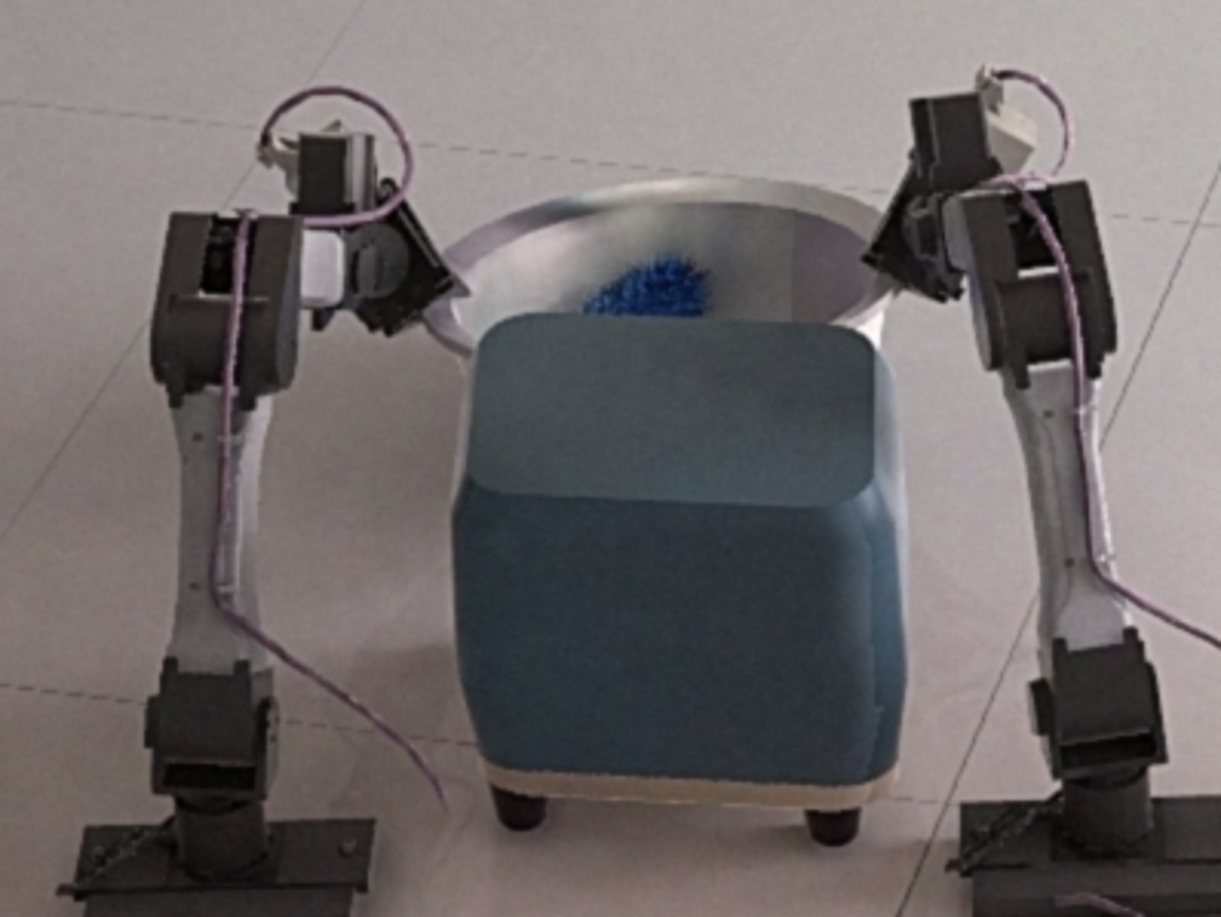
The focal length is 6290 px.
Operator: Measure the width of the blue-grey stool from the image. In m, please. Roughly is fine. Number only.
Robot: 0.3
